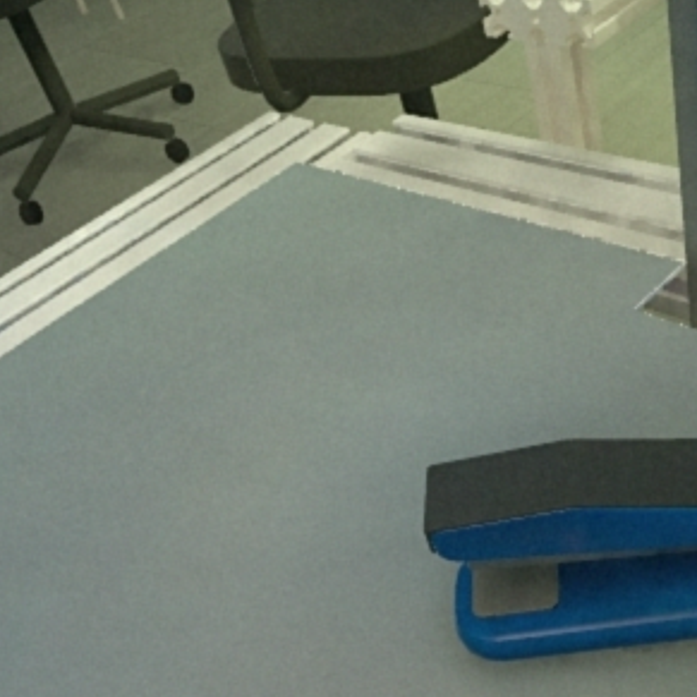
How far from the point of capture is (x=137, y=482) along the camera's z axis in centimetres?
37.0

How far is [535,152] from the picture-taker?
49.9 centimetres

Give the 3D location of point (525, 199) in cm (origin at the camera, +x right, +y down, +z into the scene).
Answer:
(8.1, -6.7, 47.7)

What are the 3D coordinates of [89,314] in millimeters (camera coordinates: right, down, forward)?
(-112, -13, 477)

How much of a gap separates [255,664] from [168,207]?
1.054 feet

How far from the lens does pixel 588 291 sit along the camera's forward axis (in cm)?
38.5

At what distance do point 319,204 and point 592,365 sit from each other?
19.2cm

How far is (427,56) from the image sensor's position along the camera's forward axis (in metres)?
1.432

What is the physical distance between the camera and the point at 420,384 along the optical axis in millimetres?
369

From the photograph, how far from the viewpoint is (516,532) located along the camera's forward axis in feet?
0.784

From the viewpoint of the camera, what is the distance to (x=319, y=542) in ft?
1.047

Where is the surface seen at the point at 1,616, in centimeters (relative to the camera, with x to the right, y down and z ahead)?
(-10.9, 8.5, 33.4)

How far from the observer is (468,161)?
0.508 meters

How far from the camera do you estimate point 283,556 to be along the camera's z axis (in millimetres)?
319

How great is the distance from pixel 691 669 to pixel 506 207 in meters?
0.261
